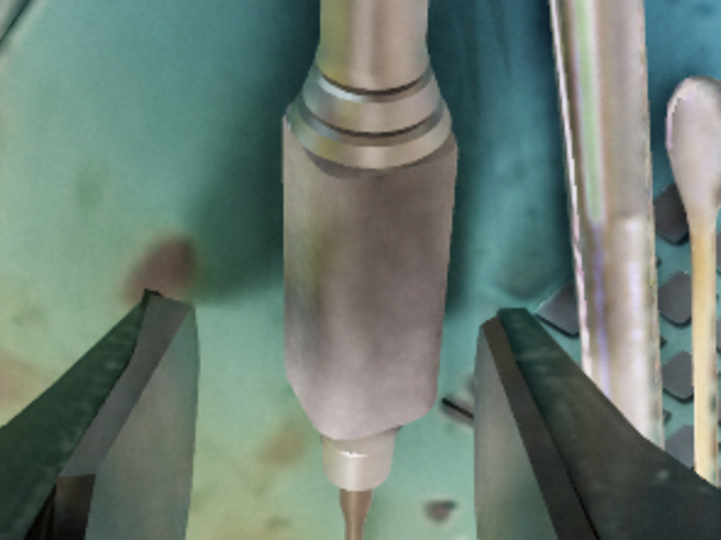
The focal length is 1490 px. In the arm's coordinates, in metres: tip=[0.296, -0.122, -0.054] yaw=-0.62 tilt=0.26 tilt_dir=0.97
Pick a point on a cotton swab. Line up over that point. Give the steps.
Cotton swab: at (700, 140)
Going straight down, the gripper lands at: (332, 240)
Offset right in the picture ≈ 0.034 m
Offset up in the picture ≈ 0.017 m
Picture right, in the arm's axes = (cos(yaw), sin(yaw)) = (cos(-0.62), sin(-0.62)) = (0.814, -0.581)
Picture up, in the arm's axes = (-sin(yaw), cos(yaw)) = (0.581, 0.814)
Move = offset right × picture right + offset up × picture up = 0.034 × (0.814, -0.581) + 0.017 × (0.581, 0.814) = (0.038, -0.006) m
New position = tip + move = (0.296, -0.122) + (0.038, -0.006) = (0.334, -0.128) m
Distance to move = √(0.038² + (-0.006)²) = 0.038 m
Already lined up (within 0.02 m)? 0.038 ≥ 0.02, so no
